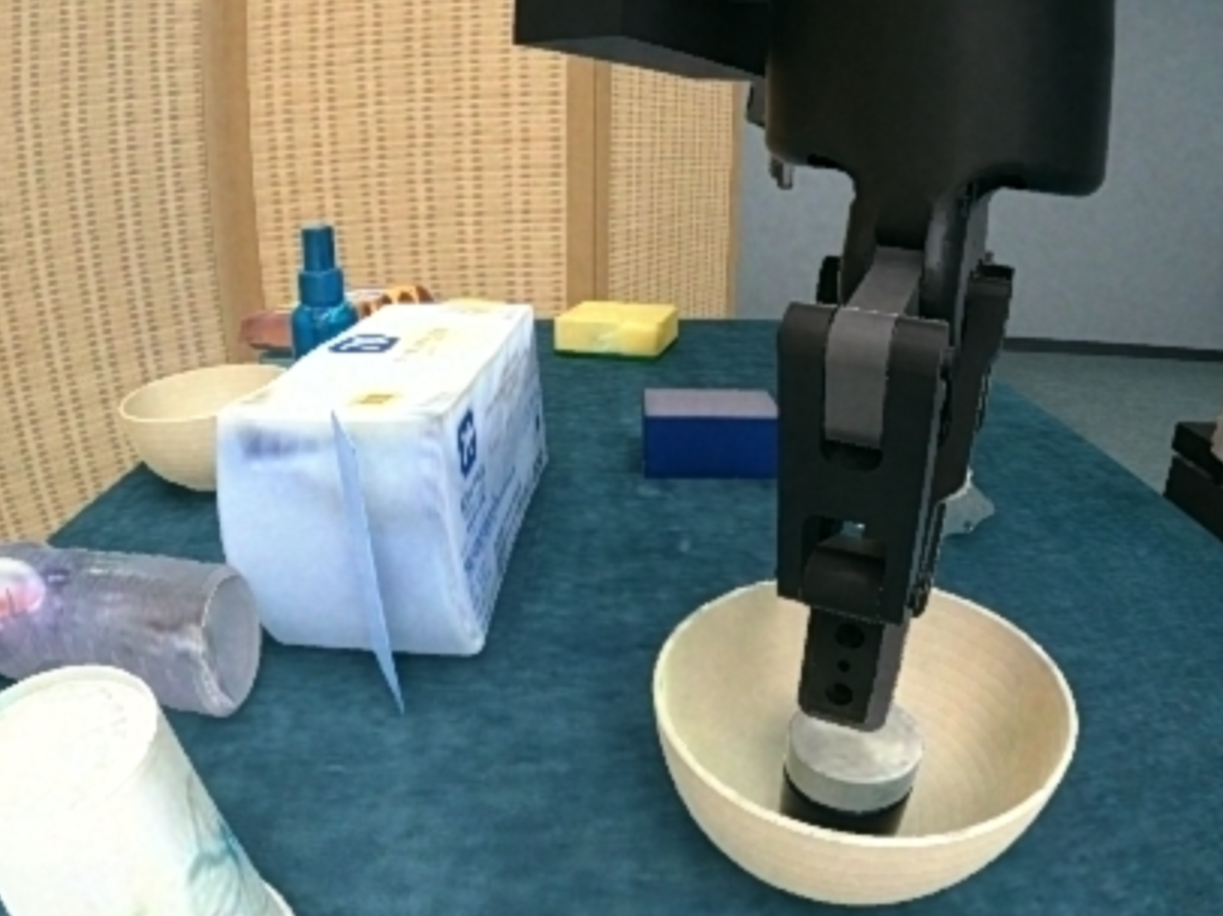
What's the length of the vector from the white paper cup at (82, 751) to the clear plastic bottle at (73, 592)?
146 millimetres
So how far is the yellow sponge at (619, 326) from the rectangular box at (703, 435)?
279 millimetres
If you measured the yellow sponge at (619, 326) with a tape, what would you get along its longest side?
121 millimetres
